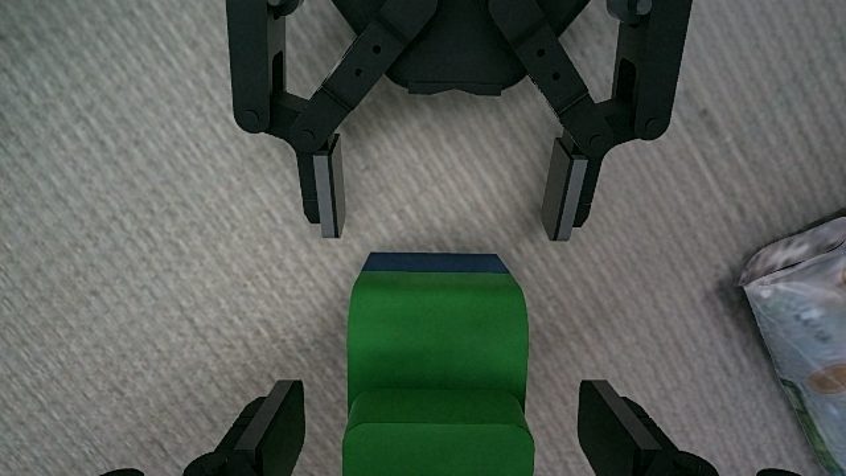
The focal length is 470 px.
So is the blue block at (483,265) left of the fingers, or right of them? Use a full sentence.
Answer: With respect to the fingers, the blue block at (483,265) is located on the right.
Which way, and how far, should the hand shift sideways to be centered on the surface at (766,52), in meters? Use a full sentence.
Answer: The arm's lateral step to align the jaws with the surface at (766,52) is 0.152 m to the right.
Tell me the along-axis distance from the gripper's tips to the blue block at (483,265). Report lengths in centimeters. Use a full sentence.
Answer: Along the gripper's pointing direction, the blue block at (483,265) lies ahead of the fingertips by 6.2 cm.
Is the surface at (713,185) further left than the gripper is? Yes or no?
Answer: No
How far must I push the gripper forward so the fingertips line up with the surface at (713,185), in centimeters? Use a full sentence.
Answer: For the fingertips to be even with the surface at (713,185), the arm must advance 8.6 cm.
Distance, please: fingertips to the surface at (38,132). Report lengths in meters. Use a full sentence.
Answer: The distance from the fingertips to the surface at (38,132) is 0.223 m.
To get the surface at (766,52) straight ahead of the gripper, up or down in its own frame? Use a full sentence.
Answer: In the end effector's frame, pointing straight at the surface at (766,52) requires the gripper to move up.
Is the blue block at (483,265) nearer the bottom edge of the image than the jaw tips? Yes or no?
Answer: No.
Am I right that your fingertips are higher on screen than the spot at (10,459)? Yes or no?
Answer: Yes.
